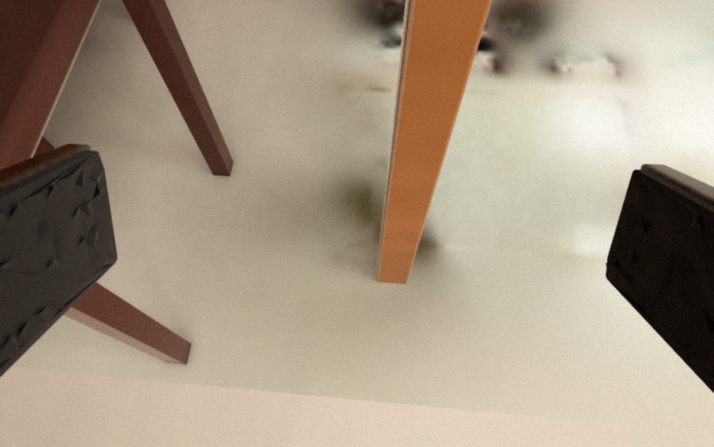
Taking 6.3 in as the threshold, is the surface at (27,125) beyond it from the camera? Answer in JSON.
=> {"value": true}
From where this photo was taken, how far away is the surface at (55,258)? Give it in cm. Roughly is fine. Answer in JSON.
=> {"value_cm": 8}
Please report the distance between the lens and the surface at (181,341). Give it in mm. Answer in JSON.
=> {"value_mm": 664}
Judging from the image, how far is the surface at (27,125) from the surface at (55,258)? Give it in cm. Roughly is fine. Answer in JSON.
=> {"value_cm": 32}
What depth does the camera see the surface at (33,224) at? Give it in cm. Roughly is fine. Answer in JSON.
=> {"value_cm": 7}
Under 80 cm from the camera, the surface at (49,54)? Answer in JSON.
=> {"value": true}
